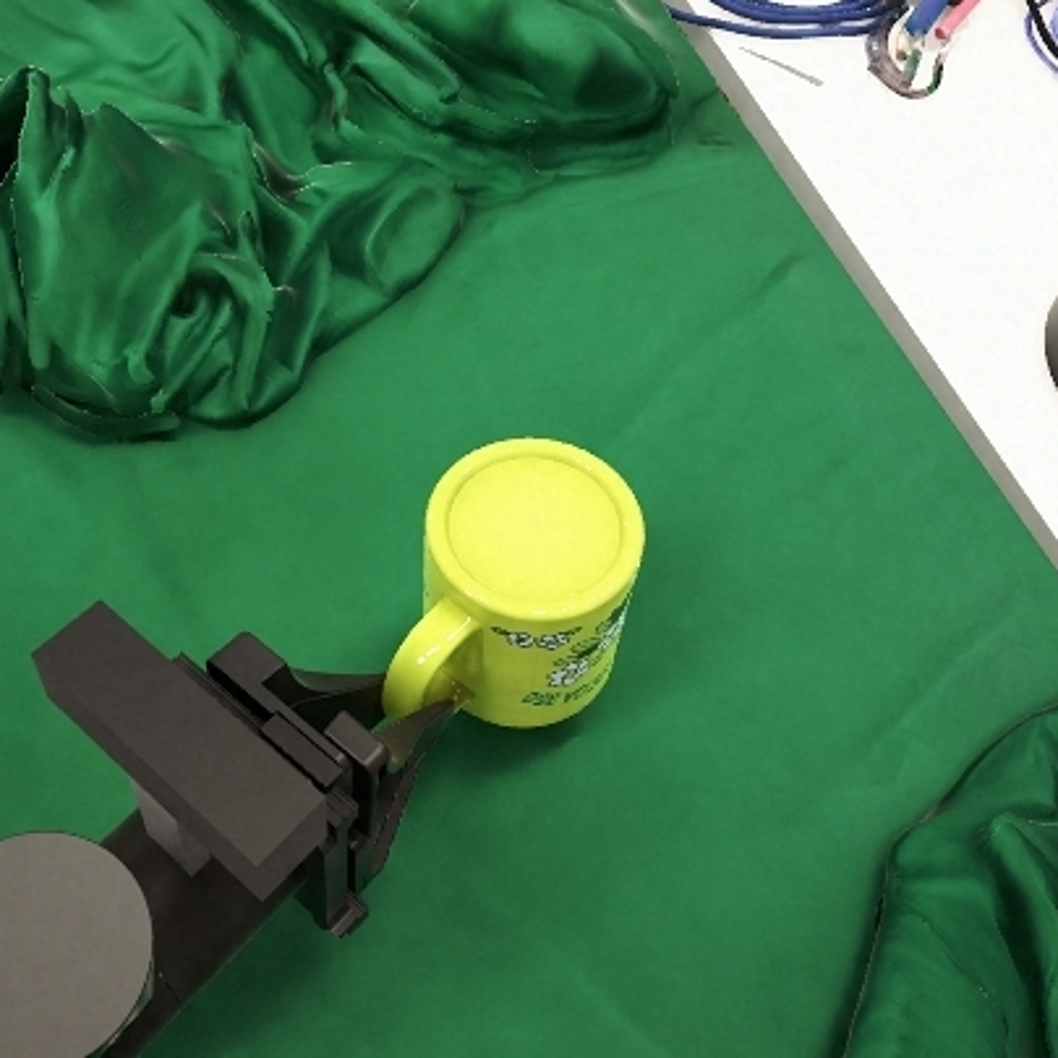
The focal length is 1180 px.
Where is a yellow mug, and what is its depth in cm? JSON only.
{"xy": [502, 659], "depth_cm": 45.8}
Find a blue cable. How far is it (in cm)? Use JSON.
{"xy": [805, 16], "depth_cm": 85.1}
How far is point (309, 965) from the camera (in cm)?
49.1
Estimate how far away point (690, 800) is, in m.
0.526
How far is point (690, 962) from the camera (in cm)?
48.7
